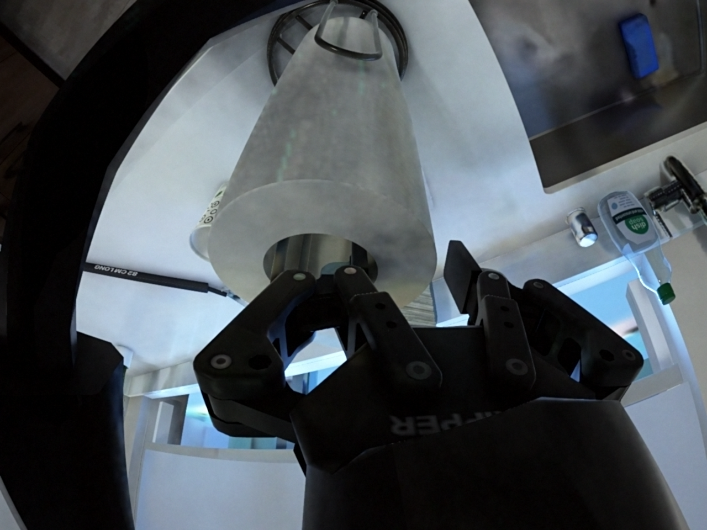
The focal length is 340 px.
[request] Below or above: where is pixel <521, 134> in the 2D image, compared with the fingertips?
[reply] above
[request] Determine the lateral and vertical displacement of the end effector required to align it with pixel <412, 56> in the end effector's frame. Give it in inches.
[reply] right 2 in / up 5 in
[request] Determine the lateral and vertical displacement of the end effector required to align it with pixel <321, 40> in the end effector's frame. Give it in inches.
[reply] left 2 in / up 5 in
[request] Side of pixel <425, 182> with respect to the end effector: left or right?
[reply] right
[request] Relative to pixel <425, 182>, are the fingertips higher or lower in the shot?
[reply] lower
